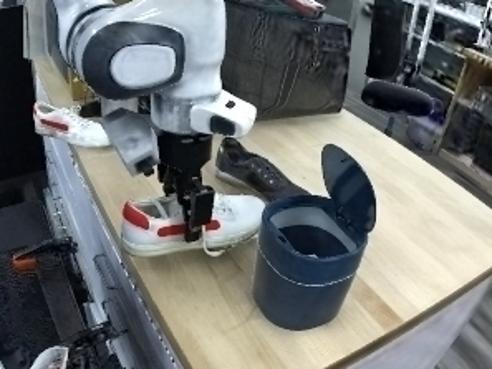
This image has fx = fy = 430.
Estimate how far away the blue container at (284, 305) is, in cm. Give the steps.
Actual span ≈ 13.3 cm
Edges: (251, 278), (340, 308)
Apparent span = √((340 − 251)² + (308 − 278)²) = 94 px
Distance = focal length × actual span / apparent span = 430 × 13.3 / 94 = 60.8 cm
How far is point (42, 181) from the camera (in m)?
2.347
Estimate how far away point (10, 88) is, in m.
2.036
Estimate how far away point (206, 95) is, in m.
0.476
